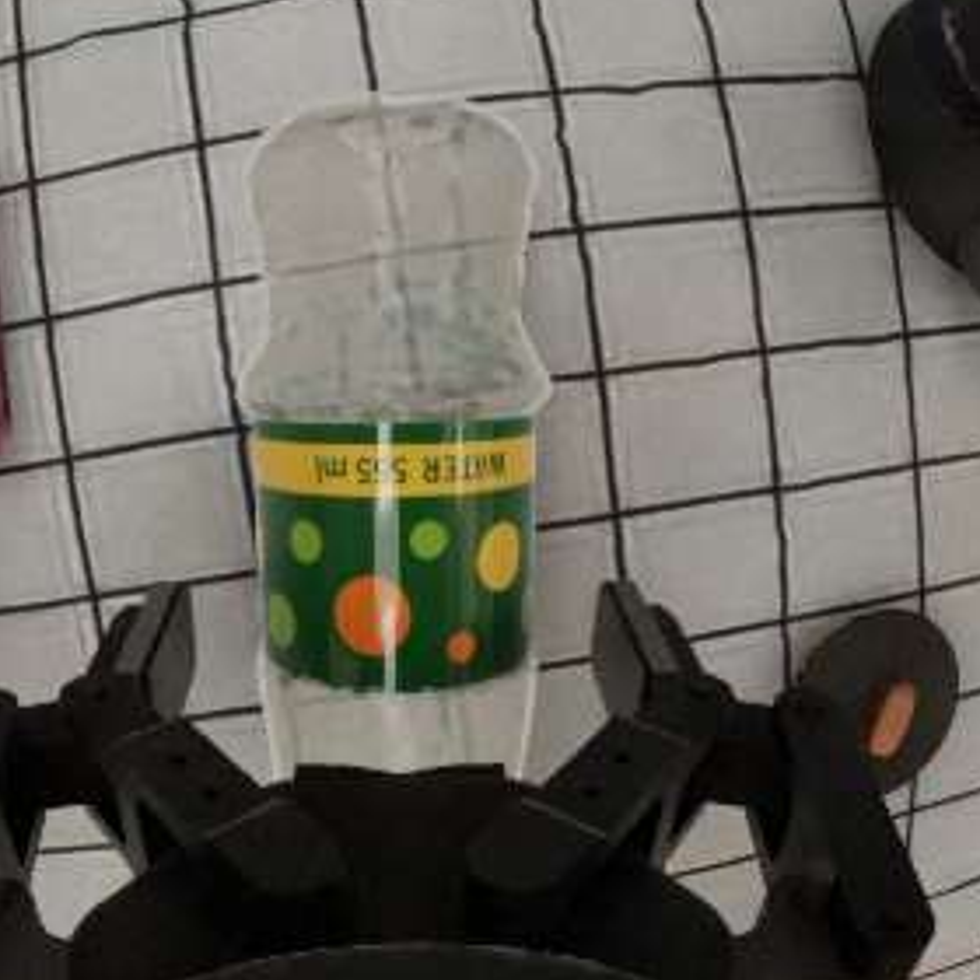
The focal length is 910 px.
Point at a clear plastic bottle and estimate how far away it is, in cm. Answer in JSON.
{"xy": [414, 400], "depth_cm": 16.5}
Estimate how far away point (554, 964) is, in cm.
6.9
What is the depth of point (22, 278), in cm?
22.9
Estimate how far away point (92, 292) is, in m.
0.229
